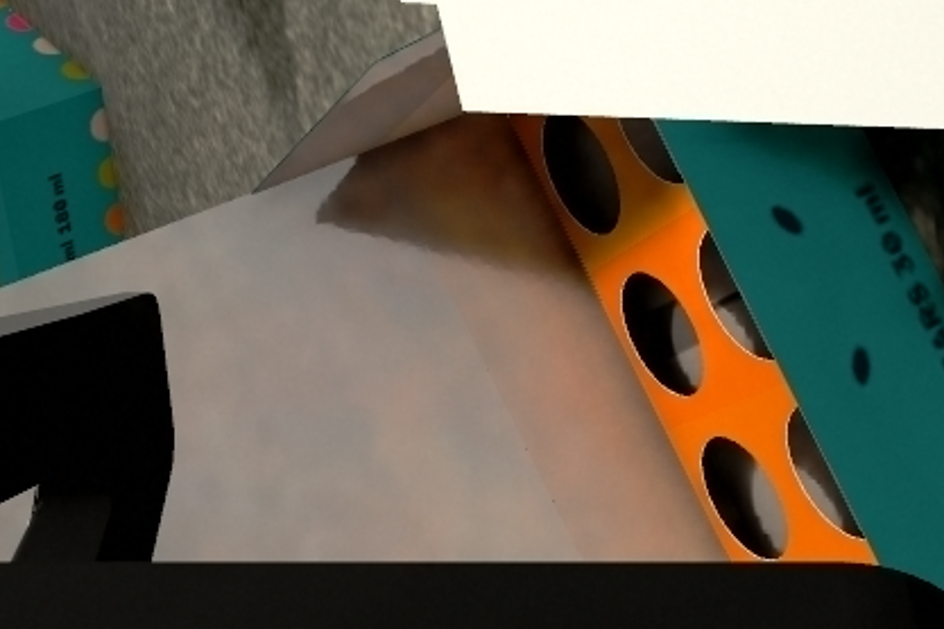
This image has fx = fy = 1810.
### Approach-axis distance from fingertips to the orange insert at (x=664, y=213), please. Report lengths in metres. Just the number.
0.379

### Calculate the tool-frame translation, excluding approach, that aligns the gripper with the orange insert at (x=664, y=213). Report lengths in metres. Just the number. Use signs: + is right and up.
0.006, -0.156

